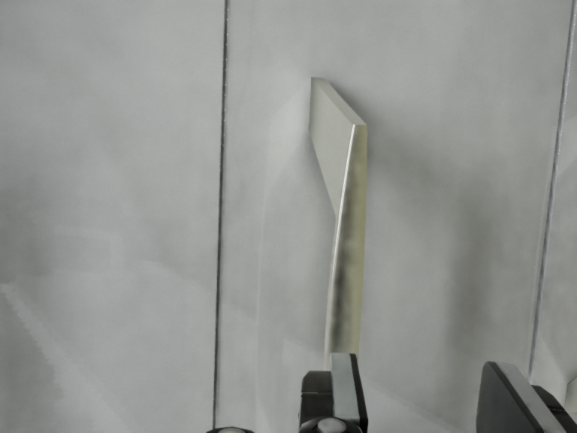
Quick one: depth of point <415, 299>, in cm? approximately 29.0 cm
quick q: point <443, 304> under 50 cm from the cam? yes
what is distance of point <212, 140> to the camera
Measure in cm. approximately 21.7 cm
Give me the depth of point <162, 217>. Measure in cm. approximately 21.2 cm
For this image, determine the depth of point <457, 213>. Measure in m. approximately 0.296 m
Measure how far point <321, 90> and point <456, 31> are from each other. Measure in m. approximately 0.081 m
